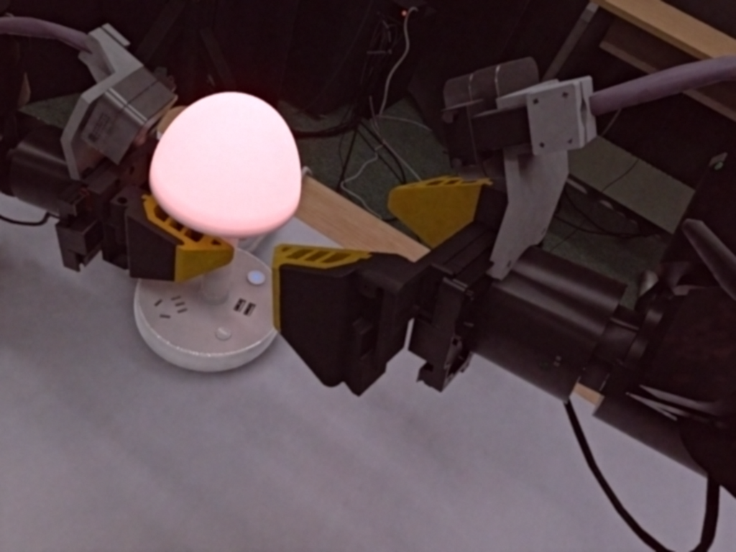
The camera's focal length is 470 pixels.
1. distance camera the table lamp at (208, 181)
1. 55 cm
2. 26 cm
3. 12 cm
4. 116 cm
2
2. What is the depth value of the surface at (483, 111)?
1. 17 cm
2. 28 cm
1
3. Range to the surface at (550, 249)?
1. 282 cm
2. 448 cm
3. 177 cm
4. 713 cm
3
4. Which is closest to the camera between the surface at (177, 342) and the surface at (515, 233)?
1. the surface at (177, 342)
2. the surface at (515, 233)
2
5. Need the farther of the surface at (254, 362) and the surface at (454, 125) from the camera.
1. the surface at (454, 125)
2. the surface at (254, 362)
2
